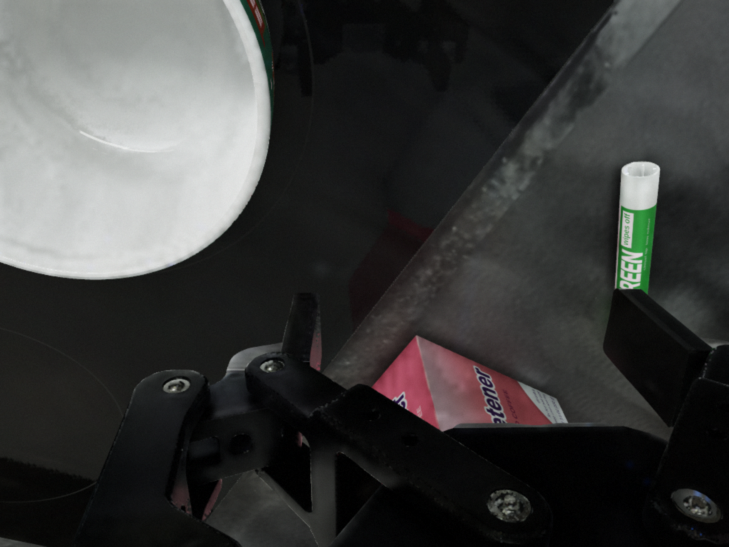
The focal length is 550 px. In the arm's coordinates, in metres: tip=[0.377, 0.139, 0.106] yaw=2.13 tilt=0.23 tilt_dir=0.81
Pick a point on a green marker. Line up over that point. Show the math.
Green marker: pixel (634, 202)
Going straight down, the gripper lands at: (404, 160)
Error right in the picture: about 0.119 m
Error up in the picture: about -0.023 m
Picture right, in the arm's axes = (cos(yaw), sin(yaw)) = (cos(2.13), sin(2.13)) = (-0.531, 0.848)
Picture up, in the arm's axes = (-sin(yaw), cos(yaw)) = (-0.848, -0.531)
Move = error right * picture right + error up * picture up = 0.119 * (-0.531, 0.848) + (-0.023) * (-0.848, -0.531) = (-0.044, 0.113) m
Goal = tip + move = (0.377, 0.139) + (-0.044, 0.113) = (0.333, 0.252) m
Distance to move = sqrt((-0.044)^2 + 0.113^2) = 0.121 m
Already lined up (within 0.02 m)? 0.121 >= 0.02, so no
